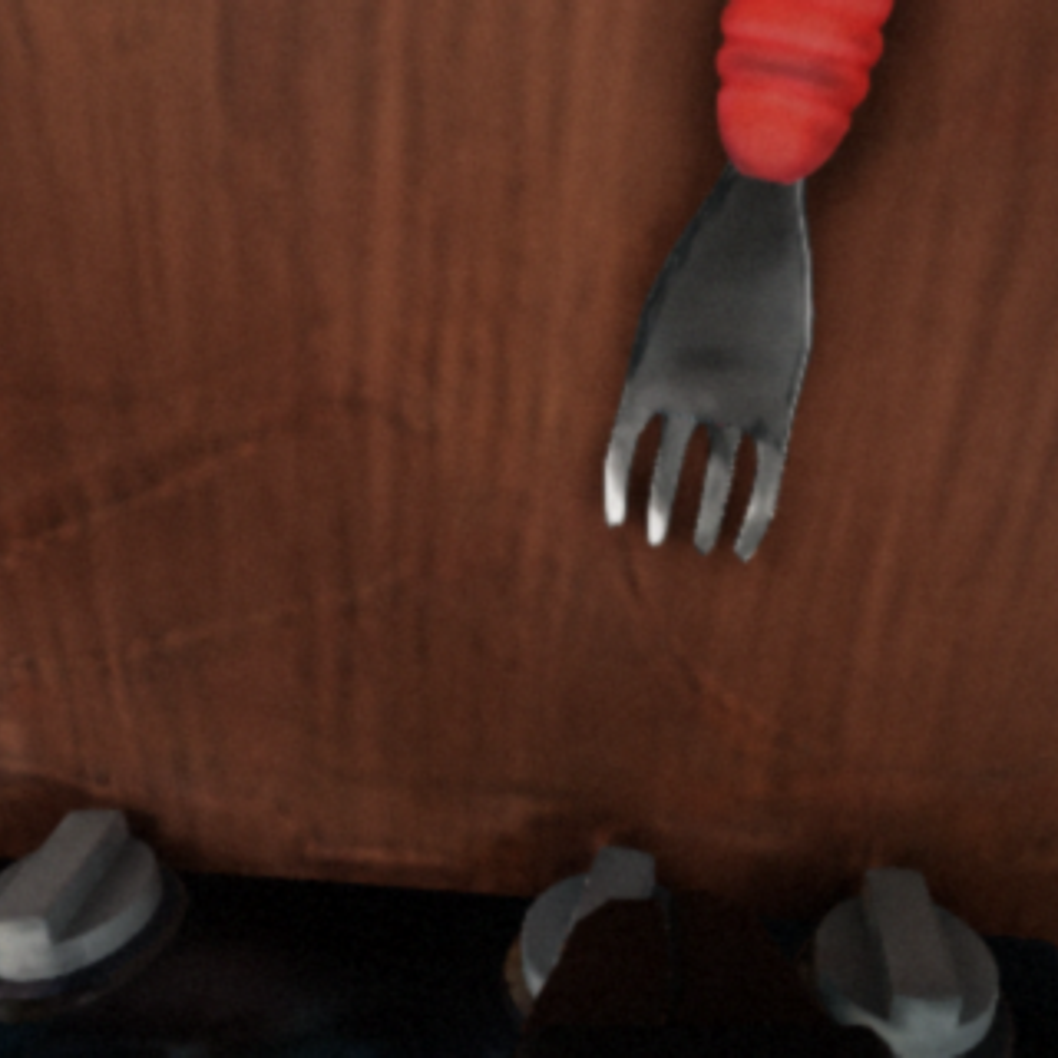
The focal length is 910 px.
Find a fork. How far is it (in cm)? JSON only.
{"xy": [772, 100], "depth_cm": 10.7}
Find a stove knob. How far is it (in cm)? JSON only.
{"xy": [41, 914], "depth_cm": 14.4}
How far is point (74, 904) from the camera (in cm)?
15.1
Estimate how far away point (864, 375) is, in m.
0.13
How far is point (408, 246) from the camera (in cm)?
13.1
